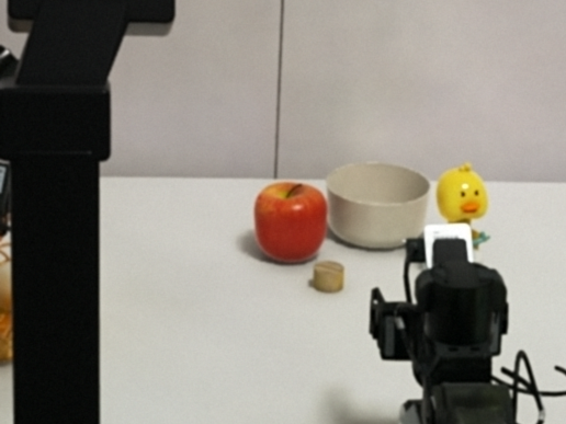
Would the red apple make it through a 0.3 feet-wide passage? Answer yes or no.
yes
